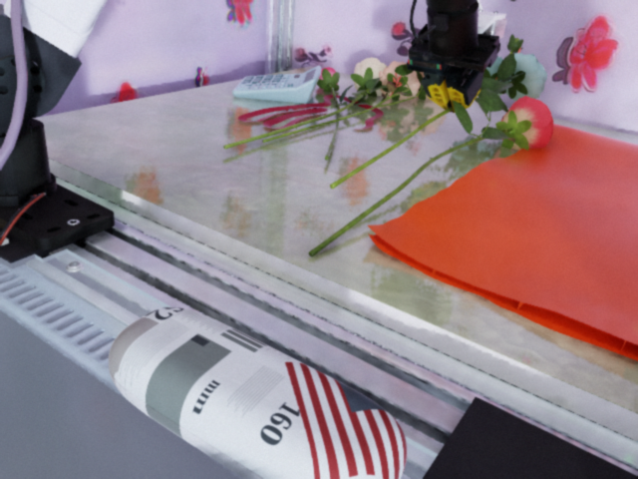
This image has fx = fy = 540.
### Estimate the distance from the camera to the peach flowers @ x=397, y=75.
93.7 cm.

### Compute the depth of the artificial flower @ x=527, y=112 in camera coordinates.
72.7 cm.

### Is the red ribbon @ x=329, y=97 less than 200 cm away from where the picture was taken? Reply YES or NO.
YES.

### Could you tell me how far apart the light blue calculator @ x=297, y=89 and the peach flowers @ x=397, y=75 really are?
18.5 cm.

